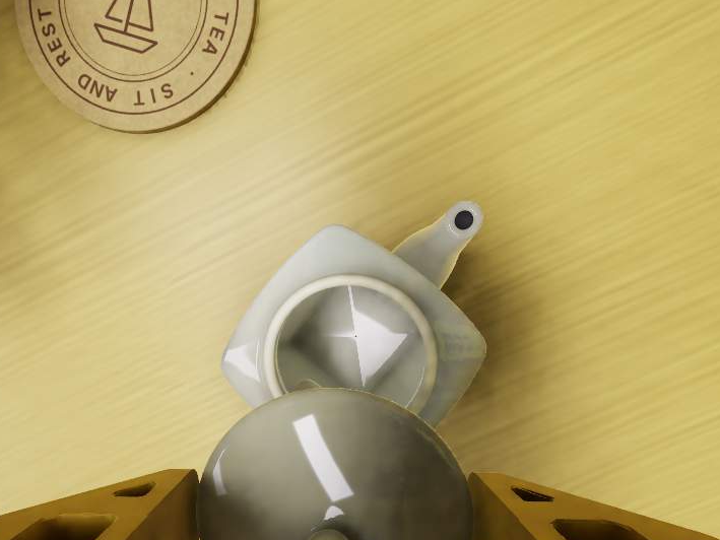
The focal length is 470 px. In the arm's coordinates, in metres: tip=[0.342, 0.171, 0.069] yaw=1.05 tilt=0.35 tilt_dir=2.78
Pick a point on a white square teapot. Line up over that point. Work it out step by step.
White square teapot: pixel (424, 334)
Spot straight below the gripper: (340, 435)
Error right in the picture ~ 0.022 m
Error up in the picture ~ 0.028 m
Picture right, in the arm's axes = (cos(yaw), sin(yaw)) = (cos(1.05), sin(1.05)) = (0.498, 0.867)
Picture up, in the arm's axes = (-sin(yaw), cos(yaw)) = (-0.867, 0.498)
Move = error right * picture right + error up * picture up = 0.022 * (0.498, 0.867) + 0.028 * (-0.867, 0.498) = (-0.013, 0.033) m
Target = tip + move = (0.342, 0.171) + (-0.013, 0.033) = (0.329, 0.204) m
Length of the move = sqrt((-0.013)**2 + 0.033**2) = 0.035 m
Lined up before the move (within 0.02 m)? 0.035 >= 0.02, so no
